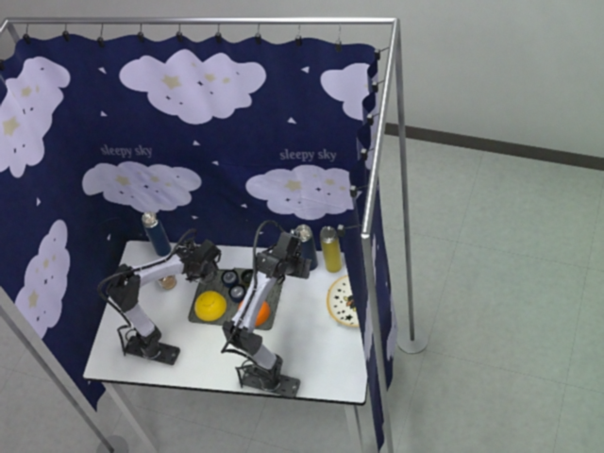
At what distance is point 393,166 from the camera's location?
14.474 feet

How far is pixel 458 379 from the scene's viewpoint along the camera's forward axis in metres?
3.667

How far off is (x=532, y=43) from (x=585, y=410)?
157.7 cm

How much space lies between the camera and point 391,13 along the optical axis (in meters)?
3.885

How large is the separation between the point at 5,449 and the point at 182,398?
799 millimetres

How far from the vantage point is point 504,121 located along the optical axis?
4191 mm

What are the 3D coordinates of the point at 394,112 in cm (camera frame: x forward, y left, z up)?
(440.6, -47.3, 58.4)

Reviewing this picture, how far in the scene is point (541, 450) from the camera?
11.287 feet

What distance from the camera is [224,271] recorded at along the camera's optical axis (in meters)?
3.249

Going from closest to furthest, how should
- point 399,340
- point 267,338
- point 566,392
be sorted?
1. point 267,338
2. point 566,392
3. point 399,340

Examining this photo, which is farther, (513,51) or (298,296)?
(513,51)

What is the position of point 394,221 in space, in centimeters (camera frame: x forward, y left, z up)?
(420.5, -45.1, 2.5)

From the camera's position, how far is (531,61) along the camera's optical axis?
151.07 inches

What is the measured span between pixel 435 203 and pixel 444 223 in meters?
0.128

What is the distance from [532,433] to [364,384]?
3.220 feet

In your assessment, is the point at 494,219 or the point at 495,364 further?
the point at 494,219

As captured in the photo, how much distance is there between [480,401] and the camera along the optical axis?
359.6 centimetres
